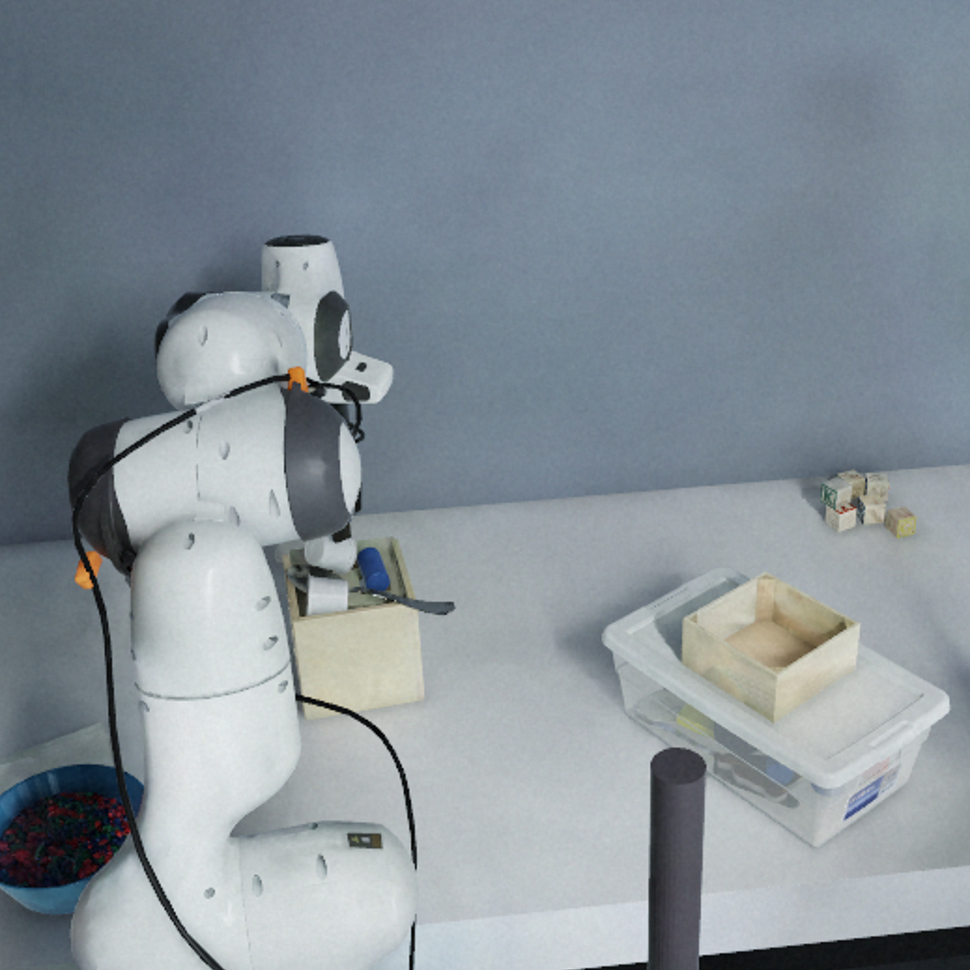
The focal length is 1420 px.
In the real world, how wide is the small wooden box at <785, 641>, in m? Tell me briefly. roughly 0.15 meters
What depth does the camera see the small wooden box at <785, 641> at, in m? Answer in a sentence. I'd say 1.55 meters.
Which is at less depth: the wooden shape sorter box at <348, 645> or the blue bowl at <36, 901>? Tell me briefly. The blue bowl.
